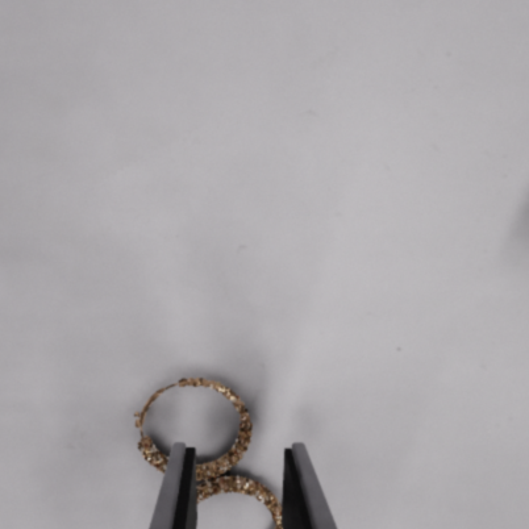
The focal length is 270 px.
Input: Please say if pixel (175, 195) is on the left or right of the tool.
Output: left
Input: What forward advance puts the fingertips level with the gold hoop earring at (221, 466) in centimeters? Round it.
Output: 2
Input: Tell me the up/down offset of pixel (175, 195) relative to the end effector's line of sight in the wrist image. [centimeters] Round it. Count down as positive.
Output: -9
